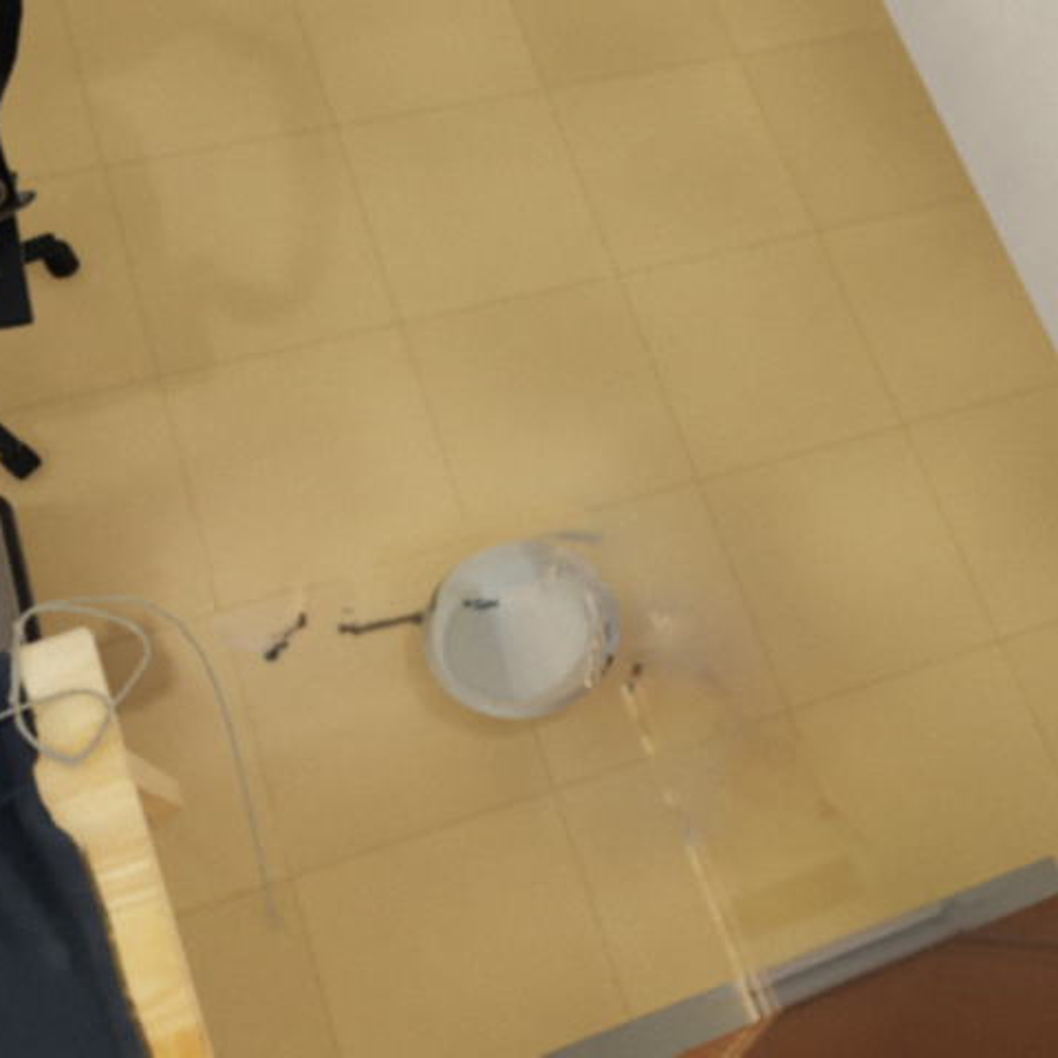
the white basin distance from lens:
170 cm
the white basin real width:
30 cm
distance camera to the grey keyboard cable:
84 cm
